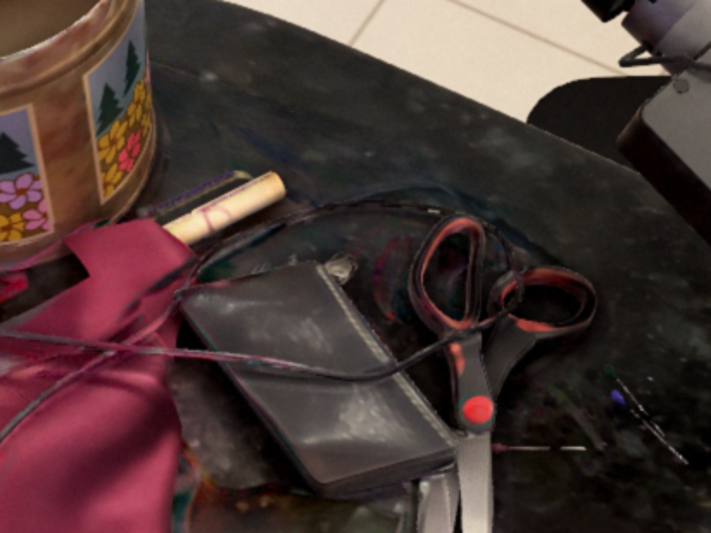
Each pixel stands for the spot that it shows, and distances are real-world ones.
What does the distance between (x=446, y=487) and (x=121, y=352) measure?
0.144m

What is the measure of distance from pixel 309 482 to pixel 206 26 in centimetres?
25.3

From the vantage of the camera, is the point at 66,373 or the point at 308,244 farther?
the point at 308,244

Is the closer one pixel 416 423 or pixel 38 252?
pixel 416 423

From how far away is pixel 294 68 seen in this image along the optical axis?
2.359 ft

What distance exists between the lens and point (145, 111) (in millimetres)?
647

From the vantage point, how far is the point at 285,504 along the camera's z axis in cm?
59.6

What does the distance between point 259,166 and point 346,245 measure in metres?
0.059

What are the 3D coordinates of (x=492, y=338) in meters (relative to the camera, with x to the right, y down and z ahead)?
(0.059, 0.031, 0.632)

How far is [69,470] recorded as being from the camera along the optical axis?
1.901 ft

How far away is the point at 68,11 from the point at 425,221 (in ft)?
0.624

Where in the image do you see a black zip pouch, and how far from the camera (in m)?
(330, 420), 0.592 m

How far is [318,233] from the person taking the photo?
66.7 centimetres

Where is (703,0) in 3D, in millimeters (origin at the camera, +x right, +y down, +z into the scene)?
(119, -91, 502)

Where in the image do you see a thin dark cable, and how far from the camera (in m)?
(47, 394), 0.587 m

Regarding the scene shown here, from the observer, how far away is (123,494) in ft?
1.914

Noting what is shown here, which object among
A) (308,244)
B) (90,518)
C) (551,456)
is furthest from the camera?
(308,244)

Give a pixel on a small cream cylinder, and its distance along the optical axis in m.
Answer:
(202, 219), 0.652 m

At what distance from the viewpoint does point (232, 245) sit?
661 mm

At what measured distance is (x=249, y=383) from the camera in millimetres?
598
